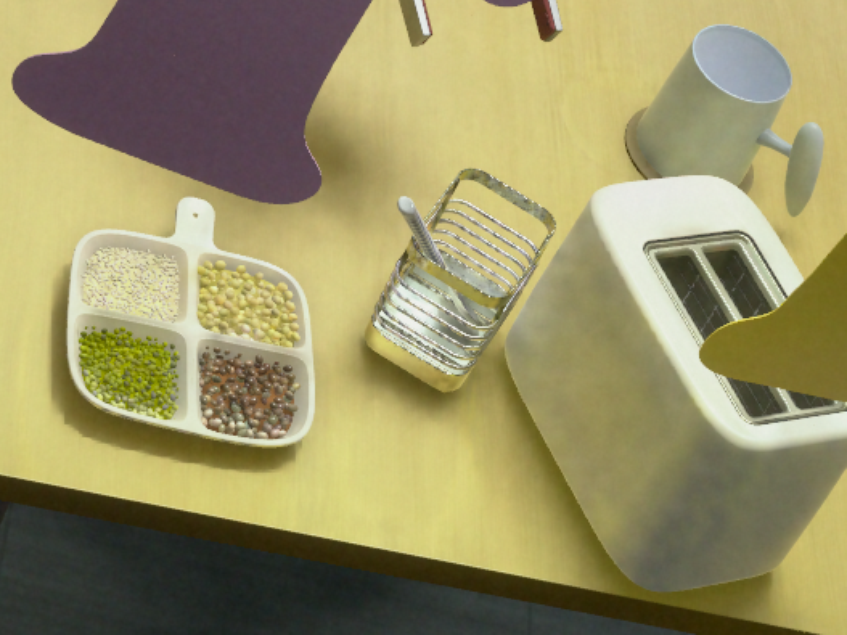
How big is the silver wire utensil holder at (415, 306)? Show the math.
Actual span ≈ 13.8 cm
Edges: (403, 368), (513, 189)
Span in the image = √((513 - 403)² + (368 - 189)²) = 210 px
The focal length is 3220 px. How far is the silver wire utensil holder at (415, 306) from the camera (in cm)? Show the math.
Depth = focal length · actual span / span in the image = 3220 · 13.8 / 210 = 211.6 cm
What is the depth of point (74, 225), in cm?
210.0
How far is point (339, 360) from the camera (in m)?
2.10
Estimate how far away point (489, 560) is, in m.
2.03
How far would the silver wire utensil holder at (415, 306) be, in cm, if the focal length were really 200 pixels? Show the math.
Depth = focal length · actual span / span in the image = 200 · 13.8 / 210 = 13.1 cm
